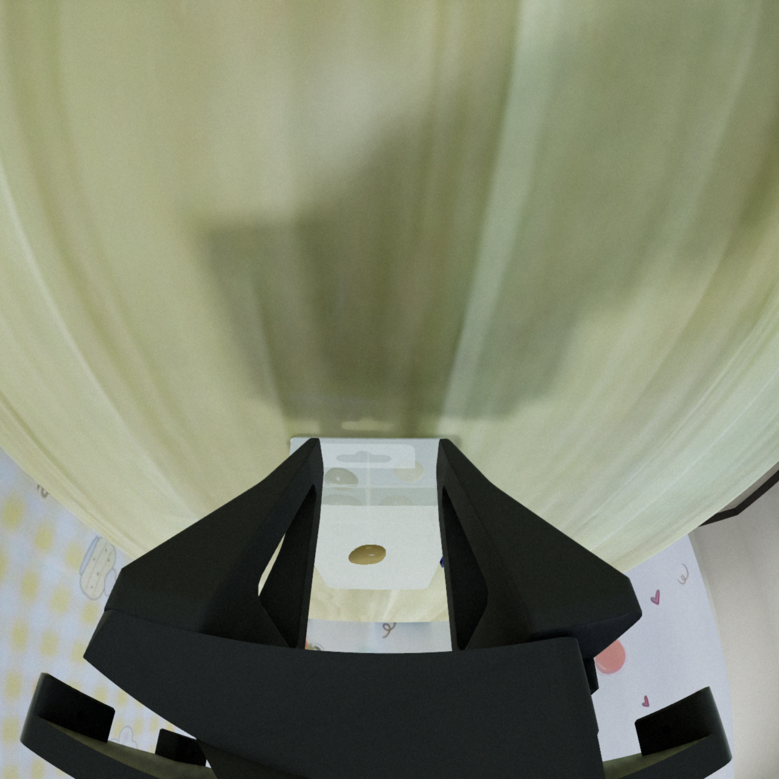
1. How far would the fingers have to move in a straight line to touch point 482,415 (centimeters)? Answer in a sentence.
I estimate 4.2 cm.
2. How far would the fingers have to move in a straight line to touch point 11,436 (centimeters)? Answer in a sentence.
I estimate 24.4 cm.
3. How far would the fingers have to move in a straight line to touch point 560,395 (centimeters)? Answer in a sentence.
I estimate 6.8 cm.
